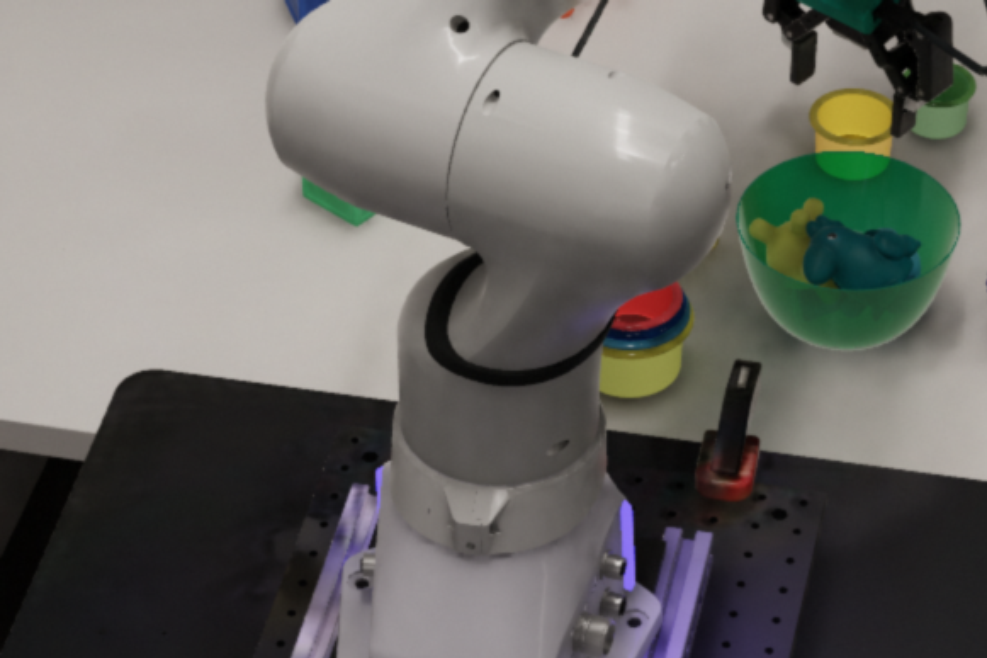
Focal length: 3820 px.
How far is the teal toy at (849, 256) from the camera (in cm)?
253.4
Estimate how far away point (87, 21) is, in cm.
286.8
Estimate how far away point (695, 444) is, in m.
2.37
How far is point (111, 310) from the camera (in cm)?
262.0
